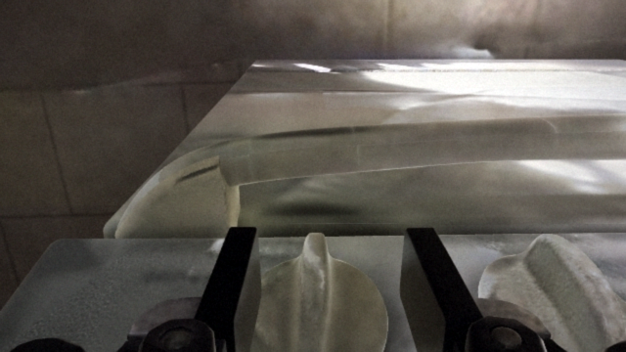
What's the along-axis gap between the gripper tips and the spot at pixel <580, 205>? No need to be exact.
Around 0.12 meters forward.
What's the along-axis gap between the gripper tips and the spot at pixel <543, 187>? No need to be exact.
Around 0.14 meters forward.
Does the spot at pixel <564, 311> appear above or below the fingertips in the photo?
In the photo, the spot at pixel <564, 311> is below the fingertips.
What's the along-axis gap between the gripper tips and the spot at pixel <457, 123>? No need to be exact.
Around 0.10 meters forward.
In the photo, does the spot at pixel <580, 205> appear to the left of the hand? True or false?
False.
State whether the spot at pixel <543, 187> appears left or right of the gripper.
It's right for the spot at pixel <543, 187>.
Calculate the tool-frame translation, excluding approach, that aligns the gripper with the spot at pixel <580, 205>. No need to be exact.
Move 0.14 meters right and 0.04 meters down.
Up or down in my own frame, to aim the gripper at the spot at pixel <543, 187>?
Go down.
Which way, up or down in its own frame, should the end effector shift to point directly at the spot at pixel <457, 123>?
Go up.
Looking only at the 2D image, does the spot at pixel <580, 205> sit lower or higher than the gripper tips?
The spot at pixel <580, 205> is higher in the 2D image.
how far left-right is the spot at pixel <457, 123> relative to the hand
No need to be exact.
0.06 meters right or so.
